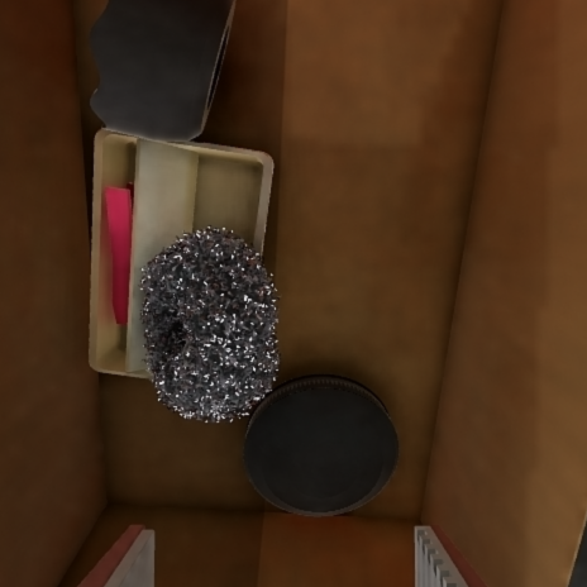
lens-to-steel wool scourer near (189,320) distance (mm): 146
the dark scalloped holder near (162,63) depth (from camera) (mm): 124
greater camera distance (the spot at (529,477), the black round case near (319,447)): black round case near (319,447)
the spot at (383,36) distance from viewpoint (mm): 174
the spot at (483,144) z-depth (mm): 182
